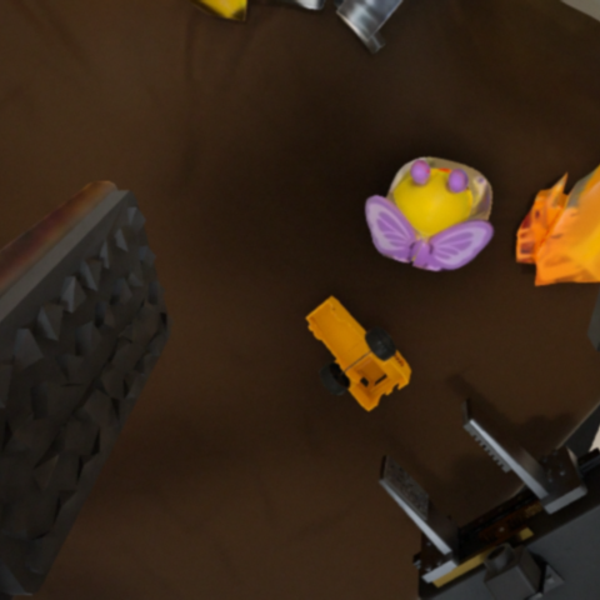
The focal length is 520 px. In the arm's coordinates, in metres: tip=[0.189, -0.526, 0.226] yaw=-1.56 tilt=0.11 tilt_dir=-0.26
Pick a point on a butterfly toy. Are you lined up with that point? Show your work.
Butterfly toy: at (449, 231)
Going straight down, the gripper lands at: (363, 88)
Gap right in the picture ≈ 0.040 m
Gap up in the picture ≈ -0.060 m
Picture right, in the arm's axes = (cos(yaw), sin(yaw)) = (cos(-1.56), sin(-1.56)) = (0.011, -1.000)
Picture up, in the arm's axes = (-sin(yaw), cos(yaw)) = (1.000, 0.011)
Move = gap right × picture right + gap up × picture up = 0.040 × (0.011, -1.000) + (-0.060) × (1.000, 0.011) = (-0.060, -0.041) m
Target = tip + move = (0.189, -0.526) + (-0.060, -0.041) = (0.129, -0.567) m
Length of the move = √((-0.060)² + (-0.041)²) = 0.073 m
Lined up (within 0.02 m)? 0.073 ≥ 0.02, so no
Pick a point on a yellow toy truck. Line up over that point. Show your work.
Yellow toy truck: at (363, 351)
Going straight down, the gripper lands at: (363, 88)
Gap right in the picture ≈ -0.002 m
Gap up in the picture ≈ -0.147 m
Picture right, in the arm's axes = (cos(yaw), sin(yaw)) = (cos(-1.56), sin(-1.56)) = (0.011, -1.000)
Picture up, in the arm's axes = (-sin(yaw), cos(yaw)) = (1.000, 0.011)
Move = gap right × picture right + gap up × picture up = -0.002 × (0.011, -1.000) + (-0.147) × (1.000, 0.011) = (-0.147, 0.000) m
Target = tip + move = (0.189, -0.526) + (-0.147, 0.000) = (0.042, -0.526) m
Length of the move = √((-0.147)² + 0.000²) = 0.147 m
Lined up before moving (within 0.02 m)? 0.147 ≥ 0.02, so no
